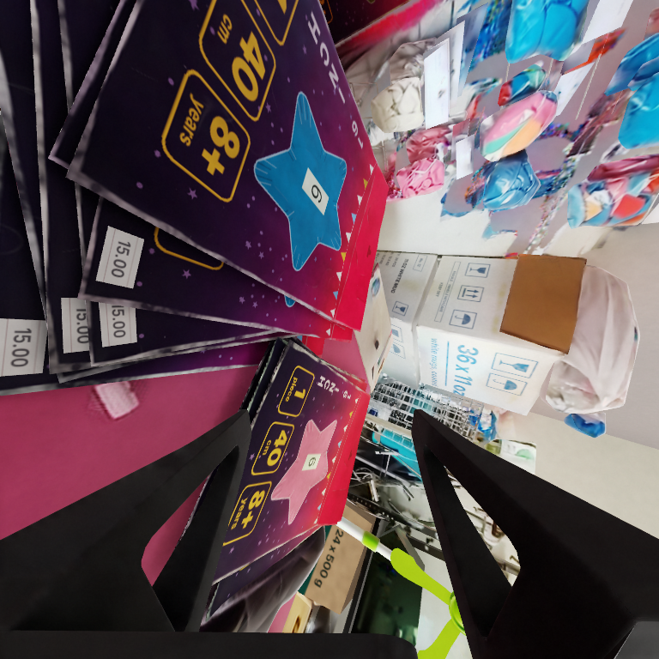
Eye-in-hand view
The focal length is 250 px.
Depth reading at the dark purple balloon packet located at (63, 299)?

Roughly 9.3cm

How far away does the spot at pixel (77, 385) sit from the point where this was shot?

Roughly 11.1cm

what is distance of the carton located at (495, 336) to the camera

Roughly 59.2cm

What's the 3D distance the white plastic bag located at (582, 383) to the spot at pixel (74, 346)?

Roughly 72.6cm

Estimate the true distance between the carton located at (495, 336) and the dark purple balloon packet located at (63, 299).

Roughly 69.8cm

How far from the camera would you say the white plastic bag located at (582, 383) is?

Roughly 49.8cm

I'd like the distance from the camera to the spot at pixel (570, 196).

Roughly 34.0cm

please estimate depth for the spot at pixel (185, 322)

Roughly 13.1cm

